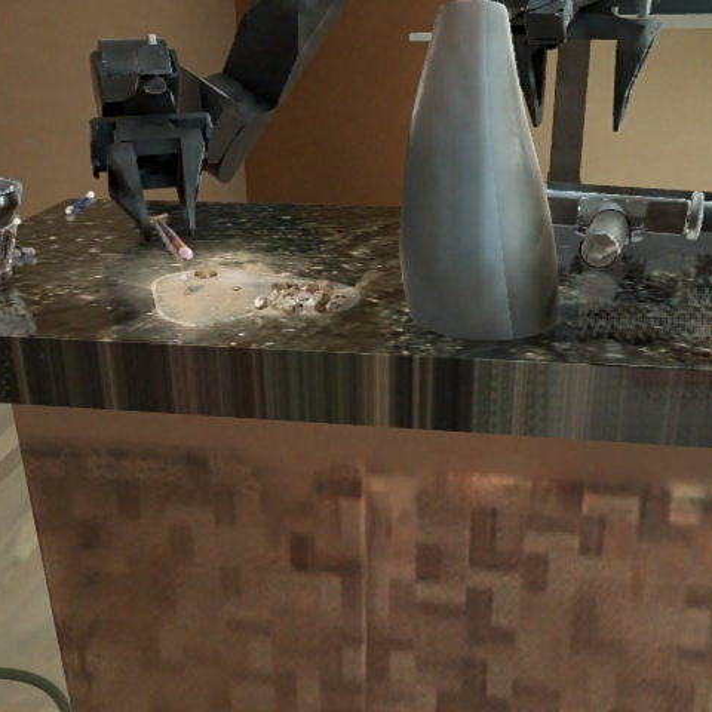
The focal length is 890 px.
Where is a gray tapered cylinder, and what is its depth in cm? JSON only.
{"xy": [462, 187], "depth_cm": 51.6}
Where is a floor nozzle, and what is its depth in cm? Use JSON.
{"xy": [640, 215], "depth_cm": 67.2}
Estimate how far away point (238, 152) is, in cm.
110.9
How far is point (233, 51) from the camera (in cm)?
111.5
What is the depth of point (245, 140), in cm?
110.5
